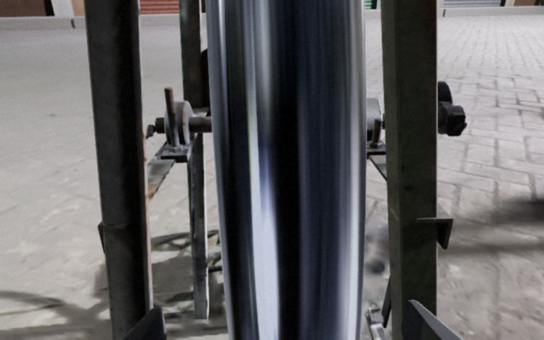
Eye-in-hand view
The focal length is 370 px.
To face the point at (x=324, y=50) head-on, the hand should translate eleven millimetres to the right and eighty-six millimetres up.
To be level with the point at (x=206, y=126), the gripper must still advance two hundred eighty millimetres.
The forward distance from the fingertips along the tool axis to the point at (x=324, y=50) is seventeen millimetres.
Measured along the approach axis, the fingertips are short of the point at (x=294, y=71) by thirteen millimetres.
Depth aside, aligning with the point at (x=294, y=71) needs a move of two millimetres to the right and eighty-two millimetres up.
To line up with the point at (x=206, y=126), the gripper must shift left.
